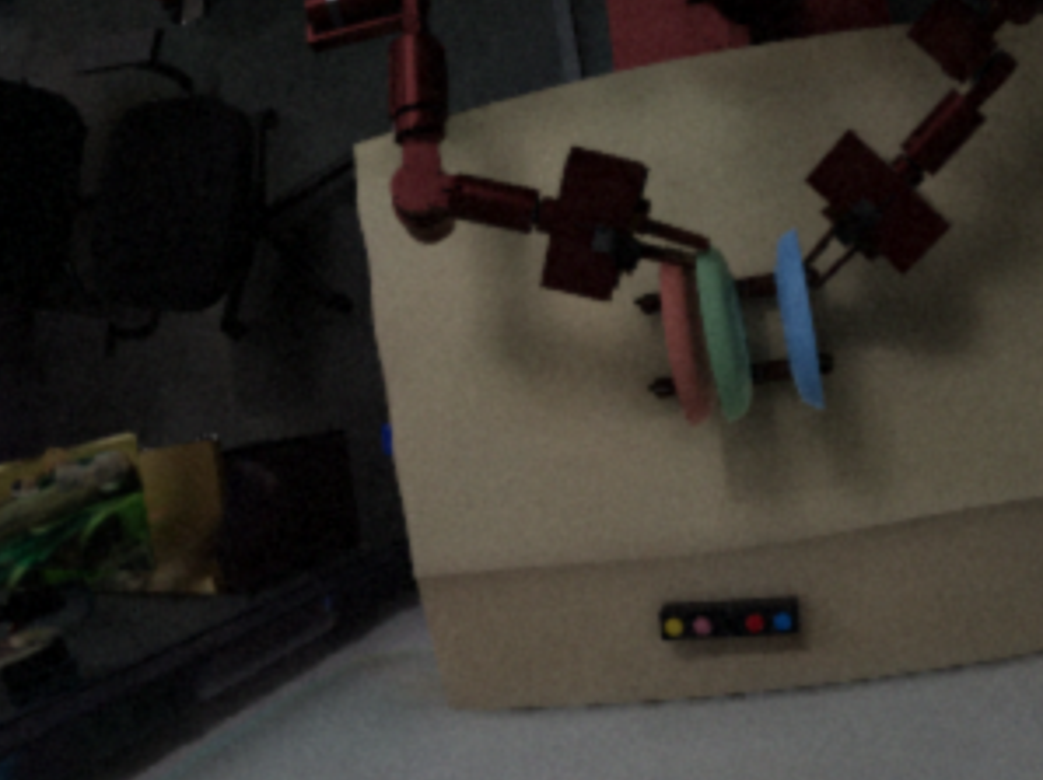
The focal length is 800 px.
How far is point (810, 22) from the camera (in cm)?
137.3
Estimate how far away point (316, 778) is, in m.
0.919
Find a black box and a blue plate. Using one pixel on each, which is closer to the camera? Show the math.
Black box: at (768, 610), depth ≈ 92.0 cm
Blue plate: at (792, 334), depth ≈ 73.0 cm
Compare the depths: 73.0 < 92.0
Closer to the camera: blue plate
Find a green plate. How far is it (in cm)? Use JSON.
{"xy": [729, 362], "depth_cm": 75.0}
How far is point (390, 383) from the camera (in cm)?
105.1
